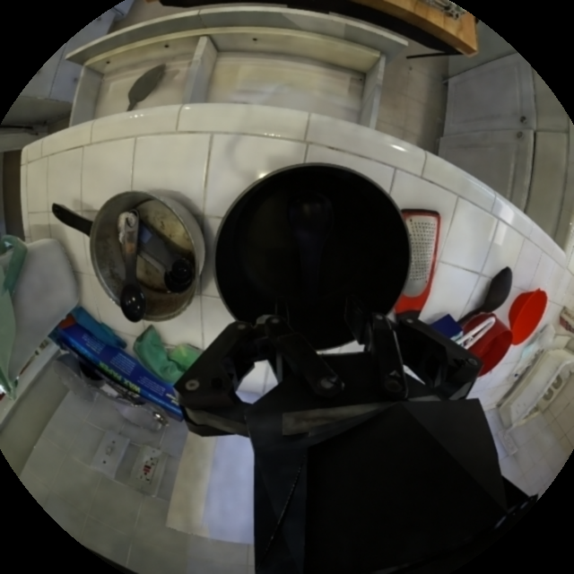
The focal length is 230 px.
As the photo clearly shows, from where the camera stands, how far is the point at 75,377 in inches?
15.14

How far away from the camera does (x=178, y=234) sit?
26.3 cm

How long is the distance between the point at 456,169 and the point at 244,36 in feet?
1.36

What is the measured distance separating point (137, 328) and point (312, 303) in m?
0.30

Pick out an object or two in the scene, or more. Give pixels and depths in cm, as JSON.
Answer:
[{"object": "green cloth", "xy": [146, 344], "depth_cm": 31.6}, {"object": "door", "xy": [462, 106], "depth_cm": 61.9}]

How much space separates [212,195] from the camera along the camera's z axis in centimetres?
24.6

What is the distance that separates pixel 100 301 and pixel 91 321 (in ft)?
0.20

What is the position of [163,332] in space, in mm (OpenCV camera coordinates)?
(-206, 76, 337)

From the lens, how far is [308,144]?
0.22 meters

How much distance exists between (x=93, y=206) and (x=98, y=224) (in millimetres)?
82

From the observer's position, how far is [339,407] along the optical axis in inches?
2.51

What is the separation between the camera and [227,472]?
0.26 meters

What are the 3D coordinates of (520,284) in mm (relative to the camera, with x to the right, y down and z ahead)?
(505, -5, 304)

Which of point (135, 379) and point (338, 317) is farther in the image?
point (135, 379)

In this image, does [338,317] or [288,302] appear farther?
[288,302]

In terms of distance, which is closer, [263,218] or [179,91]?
[263,218]

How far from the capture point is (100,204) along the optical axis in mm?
238

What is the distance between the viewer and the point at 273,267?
286 millimetres
